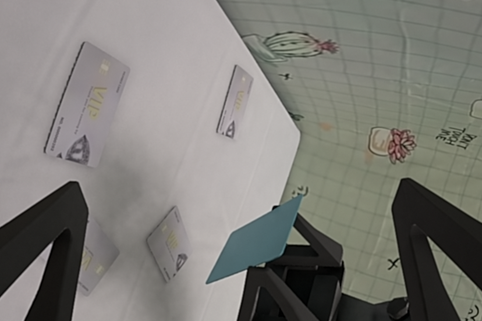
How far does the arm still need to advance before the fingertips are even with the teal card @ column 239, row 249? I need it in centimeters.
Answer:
Approx. 8.7 cm
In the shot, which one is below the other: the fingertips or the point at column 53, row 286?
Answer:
The point at column 53, row 286
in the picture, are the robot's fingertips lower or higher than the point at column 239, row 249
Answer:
Higher
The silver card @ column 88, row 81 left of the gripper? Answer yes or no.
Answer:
Yes
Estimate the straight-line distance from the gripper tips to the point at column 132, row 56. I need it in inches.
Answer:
Approx. 8.8 in
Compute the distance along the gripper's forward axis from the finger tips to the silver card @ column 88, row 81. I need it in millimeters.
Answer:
Approx. 157 mm
